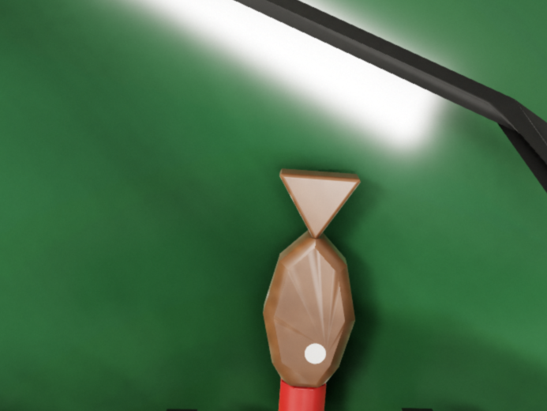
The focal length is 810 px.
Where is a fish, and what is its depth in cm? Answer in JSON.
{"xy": [308, 269], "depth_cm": 18.9}
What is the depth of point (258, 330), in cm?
20.5
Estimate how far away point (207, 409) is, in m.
0.207
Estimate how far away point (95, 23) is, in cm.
19.4
